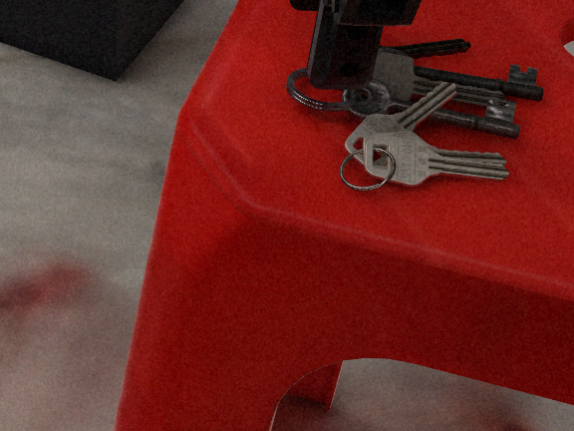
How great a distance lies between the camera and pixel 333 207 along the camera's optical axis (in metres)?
0.669

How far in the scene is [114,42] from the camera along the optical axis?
1385 millimetres

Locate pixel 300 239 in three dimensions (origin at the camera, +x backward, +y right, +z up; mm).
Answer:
(-669, 5, -8)

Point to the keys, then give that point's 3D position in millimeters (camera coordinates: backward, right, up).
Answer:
(407, 83), at (-712, 44, 48)

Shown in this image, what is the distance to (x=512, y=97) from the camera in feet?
2.360

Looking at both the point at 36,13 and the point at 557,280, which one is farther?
the point at 36,13

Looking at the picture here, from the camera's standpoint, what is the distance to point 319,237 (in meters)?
0.666

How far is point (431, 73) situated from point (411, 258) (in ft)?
0.293

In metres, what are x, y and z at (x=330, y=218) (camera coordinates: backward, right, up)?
(-0.665, 0.015, -0.001)

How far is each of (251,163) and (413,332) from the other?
0.267 ft

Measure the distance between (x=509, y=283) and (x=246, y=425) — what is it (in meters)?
0.129

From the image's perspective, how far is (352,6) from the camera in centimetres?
61.8

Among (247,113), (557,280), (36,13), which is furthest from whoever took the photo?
(36,13)

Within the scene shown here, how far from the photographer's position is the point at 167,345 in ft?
2.359

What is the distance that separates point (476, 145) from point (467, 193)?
2.6cm

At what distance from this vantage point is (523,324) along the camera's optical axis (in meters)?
0.664

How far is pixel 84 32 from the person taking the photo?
1392 millimetres

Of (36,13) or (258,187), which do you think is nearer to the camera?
(258,187)
